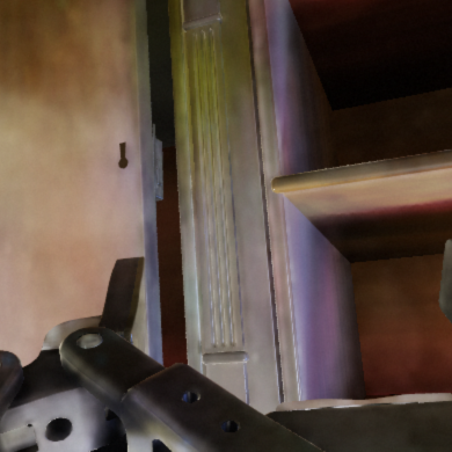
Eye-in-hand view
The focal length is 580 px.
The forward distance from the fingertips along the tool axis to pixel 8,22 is 15.4 cm.
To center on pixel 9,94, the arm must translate left.
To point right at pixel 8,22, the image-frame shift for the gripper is up.
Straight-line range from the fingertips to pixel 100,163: 10.7 cm.
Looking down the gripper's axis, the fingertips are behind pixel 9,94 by 13.2 cm.
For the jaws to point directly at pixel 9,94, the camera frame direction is up.
